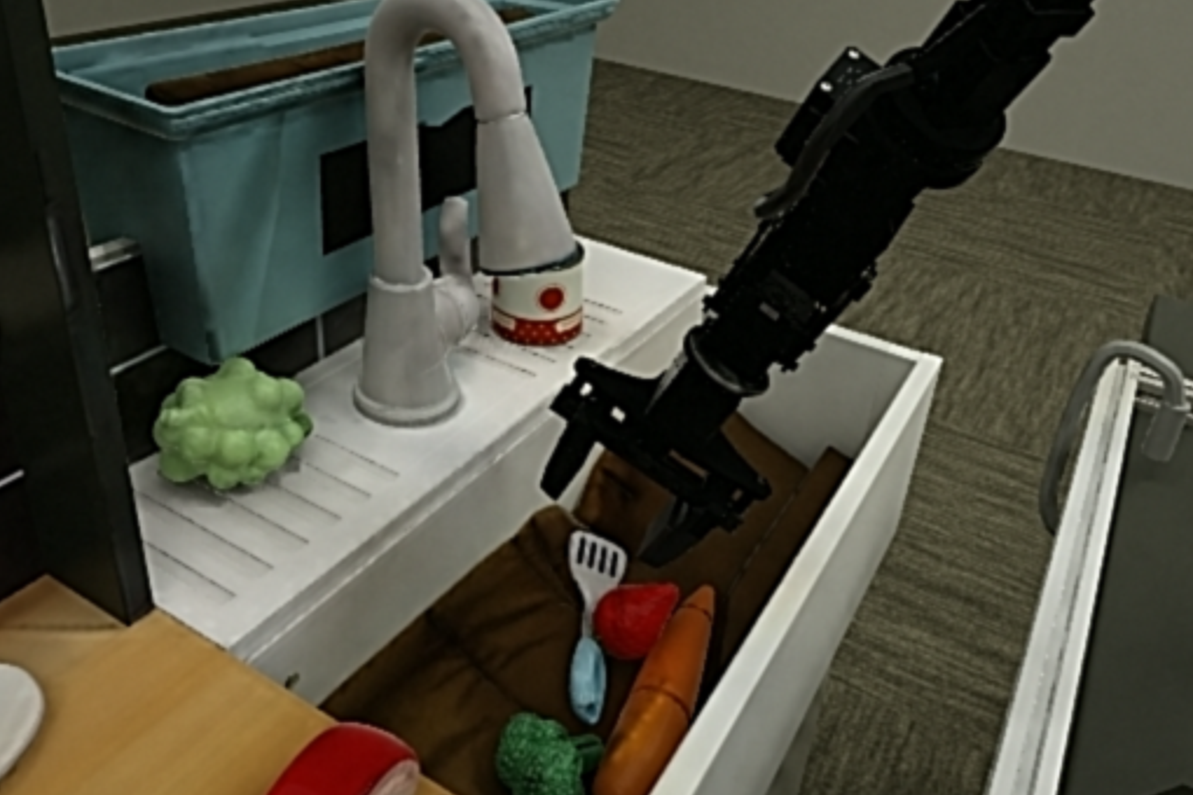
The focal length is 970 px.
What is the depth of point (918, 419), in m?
0.564
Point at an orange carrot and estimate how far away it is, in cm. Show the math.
Location: (623, 791)
Edge pixels: (631, 690), (692, 717)
Apparent size = √((692 - 631)² + (717 - 690)²) = 67 px
Physical size ≈ 3.0 cm
Depth = focal length · physical size / apparent size = 970 · 3.0 / 67 = 43.4 cm
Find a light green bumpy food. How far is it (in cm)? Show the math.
Location: (237, 415)
Edge pixels: (206, 376), (256, 483)
Apparent size = √((256 - 206)² + (483 - 376)²) = 118 px
Physical size ≈ 4.9 cm
Depth = focal length · physical size / apparent size = 970 · 4.9 / 118 = 40.3 cm
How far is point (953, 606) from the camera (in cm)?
117.2
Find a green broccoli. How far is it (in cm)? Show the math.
Location: (550, 761)
Edge pixels: (498, 753), (582, 783)
Apparent size = √((582 - 498)² + (783 - 753)²) = 89 px
Physical size ≈ 3.7 cm
Depth = focal length · physical size / apparent size = 970 · 3.7 / 89 = 40.3 cm
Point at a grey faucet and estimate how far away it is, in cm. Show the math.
Location: (415, 333)
Edge pixels: (402, 427), (417, 280)
Apparent size = √((417 - 402)² + (427 - 280)²) = 148 px
Physical size ≈ 7.0 cm
Depth = focal length · physical size / apparent size = 970 · 7.0 / 148 = 45.9 cm
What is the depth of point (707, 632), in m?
0.486
